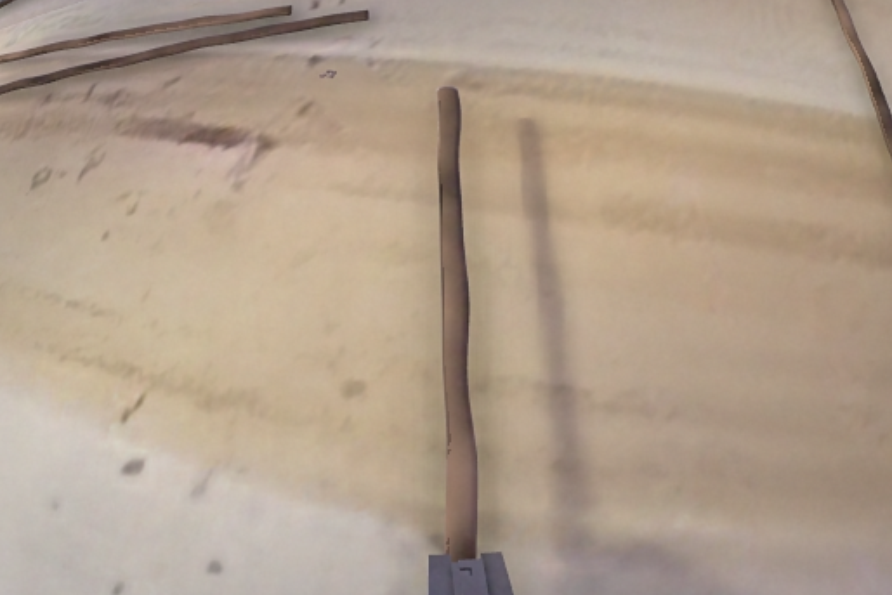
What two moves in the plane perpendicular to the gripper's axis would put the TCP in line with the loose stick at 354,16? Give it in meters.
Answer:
left: 0.027 meters, then up: 0.102 meters
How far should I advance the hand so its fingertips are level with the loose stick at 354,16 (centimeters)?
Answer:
about 16.4 centimeters
